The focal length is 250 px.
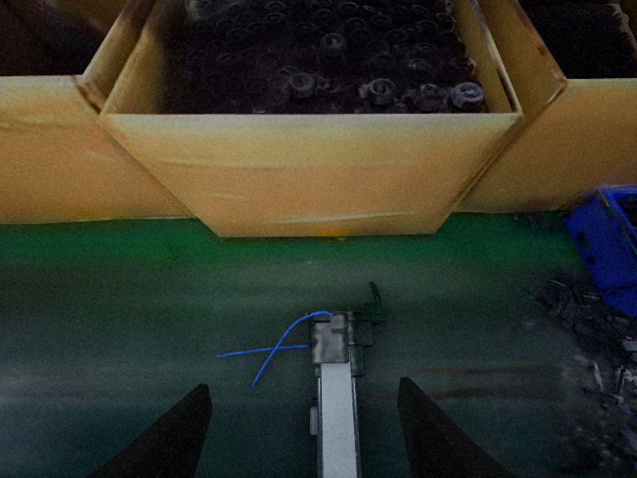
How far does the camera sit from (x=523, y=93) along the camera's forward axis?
20.9 cm

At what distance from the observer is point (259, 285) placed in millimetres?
293

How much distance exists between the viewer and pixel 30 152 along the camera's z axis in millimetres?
219

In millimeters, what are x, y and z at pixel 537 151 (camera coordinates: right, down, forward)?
(208, -83, 234)

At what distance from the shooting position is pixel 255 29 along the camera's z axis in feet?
0.78

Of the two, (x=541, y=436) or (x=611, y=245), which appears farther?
(x=611, y=245)

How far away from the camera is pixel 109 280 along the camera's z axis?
29.5 cm

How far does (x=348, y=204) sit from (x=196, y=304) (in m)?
0.21

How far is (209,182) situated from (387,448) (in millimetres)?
297

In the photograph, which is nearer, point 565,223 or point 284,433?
point 284,433

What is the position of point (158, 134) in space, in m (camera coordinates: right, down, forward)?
(-0.115, -0.075, 0.177)

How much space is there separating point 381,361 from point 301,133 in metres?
0.23

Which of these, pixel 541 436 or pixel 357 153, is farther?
pixel 541 436

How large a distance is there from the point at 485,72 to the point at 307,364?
31.4 centimetres

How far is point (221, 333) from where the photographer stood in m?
0.27

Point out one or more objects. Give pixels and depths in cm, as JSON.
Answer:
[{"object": "mechanical assembly", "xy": [342, 344], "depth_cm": 21.9}, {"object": "dark disc", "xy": [430, 100], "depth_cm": 18.2}]

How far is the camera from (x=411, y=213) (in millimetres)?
274

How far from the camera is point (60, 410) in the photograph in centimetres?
24.3
